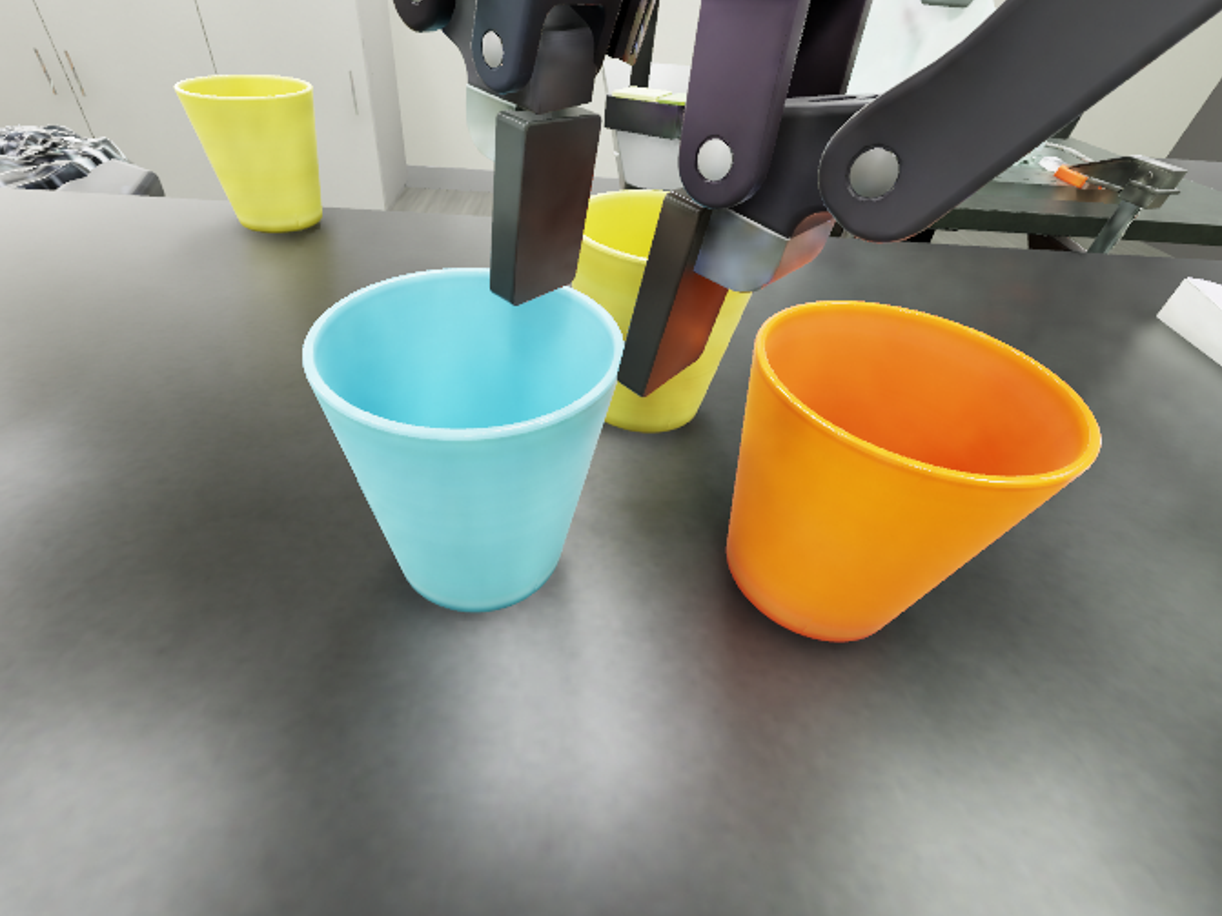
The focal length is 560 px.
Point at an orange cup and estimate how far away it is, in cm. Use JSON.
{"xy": [949, 447], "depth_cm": 17.0}
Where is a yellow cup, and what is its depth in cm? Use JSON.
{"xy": [263, 128], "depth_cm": 33.9}
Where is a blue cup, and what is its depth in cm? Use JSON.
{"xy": [432, 357], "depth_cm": 17.9}
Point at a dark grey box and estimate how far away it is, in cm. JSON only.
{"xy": [656, 124], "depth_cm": 58.3}
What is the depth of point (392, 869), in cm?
12.5
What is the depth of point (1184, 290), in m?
0.355
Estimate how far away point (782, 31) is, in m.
0.060
